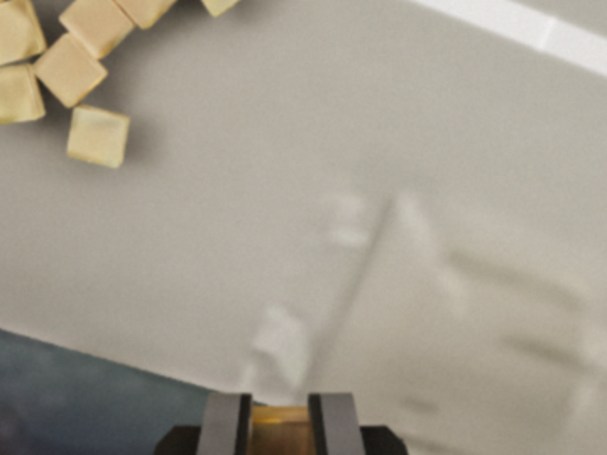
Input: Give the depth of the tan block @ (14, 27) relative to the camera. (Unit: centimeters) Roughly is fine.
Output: About 14 cm
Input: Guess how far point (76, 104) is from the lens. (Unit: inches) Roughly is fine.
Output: About 6 in
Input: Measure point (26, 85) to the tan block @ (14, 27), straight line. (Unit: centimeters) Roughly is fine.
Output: About 1 cm
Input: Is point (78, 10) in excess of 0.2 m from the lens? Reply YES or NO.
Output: NO
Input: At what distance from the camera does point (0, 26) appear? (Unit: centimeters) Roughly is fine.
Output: About 14 cm
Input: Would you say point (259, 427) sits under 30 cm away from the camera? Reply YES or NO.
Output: YES
